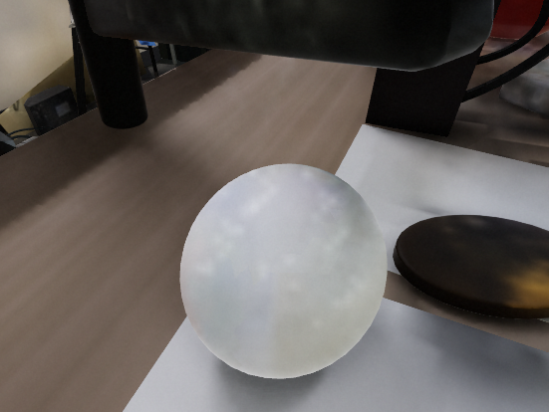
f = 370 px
Input: From the camera, how far is point (x=451, y=16)?
[A] 0.039 metres [B] 0.076 metres [C] 0.010 metres [D] 0.020 metres
Output: [B] 0.076 metres
Input: Of point (x=311, y=151) and the dark round disc at pixel (x=519, y=272), which has the smaller depth?
[A] point (x=311, y=151) [B] the dark round disc at pixel (x=519, y=272)
Output: [B] the dark round disc at pixel (x=519, y=272)
Input: What's the depth of the white ball at pixel (x=321, y=258) in this frame?
[A] 0.096 metres [B] 0.048 metres
Output: [A] 0.096 metres
Input: Point (x=495, y=316) closer than point (x=89, y=60)?
[A] No [B] Yes
Output: [B] Yes
Input: depth from camera for point (x=295, y=379)
[A] 0.127 metres [B] 0.073 metres
Output: [A] 0.127 metres
Input: need distance the white ball at pixel (x=321, y=258) to point (x=89, y=60)
[A] 0.235 metres [B] 0.163 metres
Output: [A] 0.235 metres
